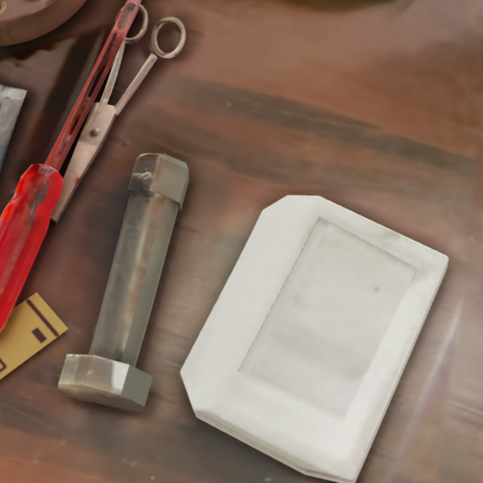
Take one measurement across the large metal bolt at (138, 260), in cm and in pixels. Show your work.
Real size ~ 14.8 cm
Edges: (99, 403), (168, 155)
Size in the image = sqrt((168 - 99)**2 + (403 - 155)**2) = 257 px
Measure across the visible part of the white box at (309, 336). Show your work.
Real size ~ 14.5 cm
Edges: (257, 449), (365, 218)
Size in the image = sqrt((365 - 257)**2 + (449 - 218)**2) = 255 px
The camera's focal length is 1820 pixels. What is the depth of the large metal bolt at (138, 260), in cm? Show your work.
Distance from the camera = focal length * real size / size in the image = 1820 * 14.8 / 257 = 104.8 cm
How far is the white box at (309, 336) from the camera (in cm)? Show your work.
Distance from the camera = focal length * real size / size in the image = 1820 * 14.5 / 255 = 103.5 cm
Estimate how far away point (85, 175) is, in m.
1.082
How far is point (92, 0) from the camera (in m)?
1.113
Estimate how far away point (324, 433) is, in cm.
100.0
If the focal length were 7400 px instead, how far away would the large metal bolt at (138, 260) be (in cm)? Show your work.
Distance from the camera = focal length * real size / size in the image = 7400 * 14.8 / 257 = 426.1 cm
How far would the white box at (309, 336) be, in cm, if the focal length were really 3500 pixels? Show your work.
Distance from the camera = focal length * real size / size in the image = 3500 * 14.5 / 255 = 199.0 cm
